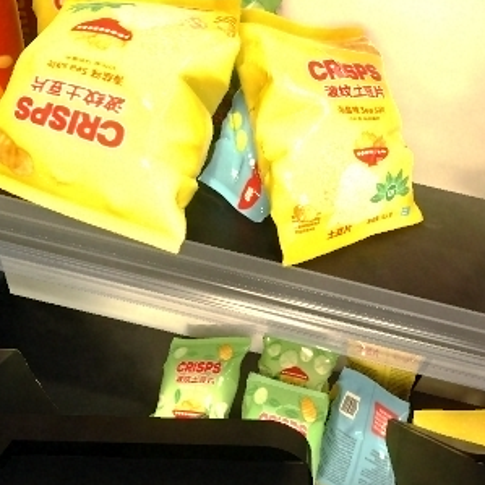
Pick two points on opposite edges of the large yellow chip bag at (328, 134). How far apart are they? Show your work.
Real size ≈ 22.4 cm
Opposite edges: (299, 24), (356, 241)
Size in the image = √((356 − 299)² + (241 − 24)²) = 224 px
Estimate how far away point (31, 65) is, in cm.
26.6
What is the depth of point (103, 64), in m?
0.26
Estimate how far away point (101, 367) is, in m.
0.66
